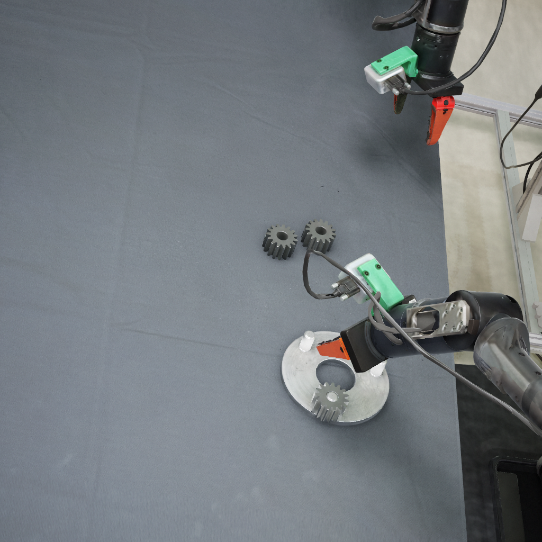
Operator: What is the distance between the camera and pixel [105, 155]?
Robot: Depth: 1.95m.
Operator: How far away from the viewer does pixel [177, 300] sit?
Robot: 1.81m.
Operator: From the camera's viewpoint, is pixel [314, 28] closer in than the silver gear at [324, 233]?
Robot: nope
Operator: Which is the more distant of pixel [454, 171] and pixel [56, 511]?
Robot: Pixel [454, 171] is the more distant one.
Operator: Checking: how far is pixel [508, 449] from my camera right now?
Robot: I'd estimate 2.55m.
